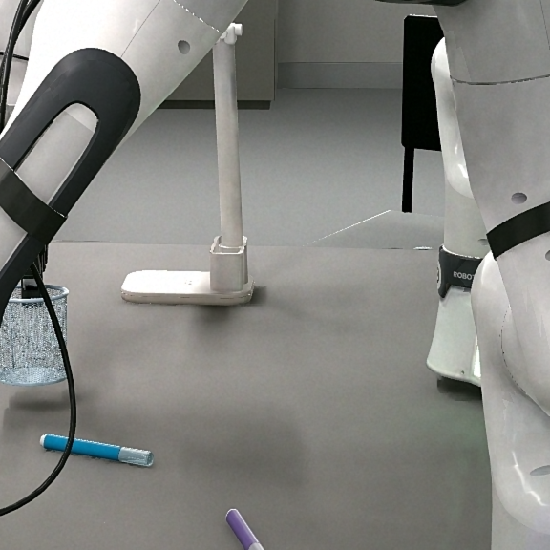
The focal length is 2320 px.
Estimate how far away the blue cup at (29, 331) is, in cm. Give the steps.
True size ≈ 9.9 cm
Endpoints: (28, 299), (31, 385)
Size in the image = √((31 - 28)² + (385 - 299)²) = 86 px
Depth = focal length · true size / size in the image = 2320 · 9.9 / 86 = 267.1 cm
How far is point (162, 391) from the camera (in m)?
2.665
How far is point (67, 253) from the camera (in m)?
3.309
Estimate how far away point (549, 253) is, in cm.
149.0
